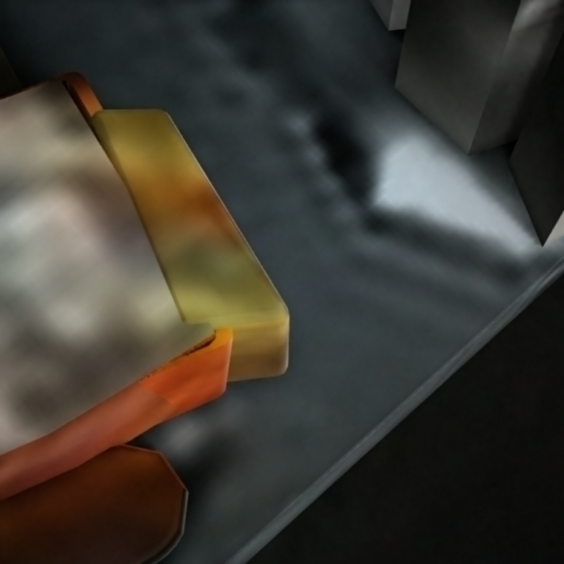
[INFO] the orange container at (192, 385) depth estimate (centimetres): 35.9
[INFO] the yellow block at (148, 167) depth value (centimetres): 35.1
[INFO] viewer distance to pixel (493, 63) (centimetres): 36.4
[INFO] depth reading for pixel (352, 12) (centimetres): 44.5
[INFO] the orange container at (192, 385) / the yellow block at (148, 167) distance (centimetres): 7.0
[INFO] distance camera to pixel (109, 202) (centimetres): 34.8
